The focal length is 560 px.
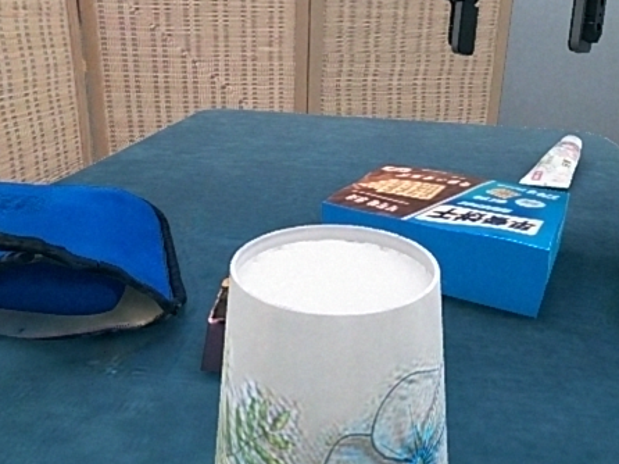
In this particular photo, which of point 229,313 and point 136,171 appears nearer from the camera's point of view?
point 229,313

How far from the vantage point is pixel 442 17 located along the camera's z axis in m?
1.353

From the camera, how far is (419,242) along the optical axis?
38.8 cm

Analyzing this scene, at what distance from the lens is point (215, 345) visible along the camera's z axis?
304 millimetres

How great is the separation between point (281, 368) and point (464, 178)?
1.272ft

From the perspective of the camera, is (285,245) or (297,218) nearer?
(285,245)

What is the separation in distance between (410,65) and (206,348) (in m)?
1.214

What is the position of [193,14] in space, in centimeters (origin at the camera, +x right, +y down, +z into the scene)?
(-25.3, -47.4, 117.2)

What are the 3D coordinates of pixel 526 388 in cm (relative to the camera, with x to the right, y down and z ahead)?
(11.5, 8.2, 30.6)

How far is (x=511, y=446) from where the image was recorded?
0.267 m

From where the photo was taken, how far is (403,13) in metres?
1.311

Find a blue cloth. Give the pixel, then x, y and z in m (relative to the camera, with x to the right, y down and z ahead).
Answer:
(78, 261), at (-0.118, 0.014, 0.289)

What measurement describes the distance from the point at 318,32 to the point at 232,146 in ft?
1.985

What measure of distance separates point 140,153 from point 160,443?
526mm

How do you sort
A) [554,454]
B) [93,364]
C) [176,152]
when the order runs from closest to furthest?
[554,454]
[93,364]
[176,152]

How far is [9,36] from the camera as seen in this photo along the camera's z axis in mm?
945

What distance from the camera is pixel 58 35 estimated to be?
1.070 meters

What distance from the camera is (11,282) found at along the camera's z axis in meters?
0.343
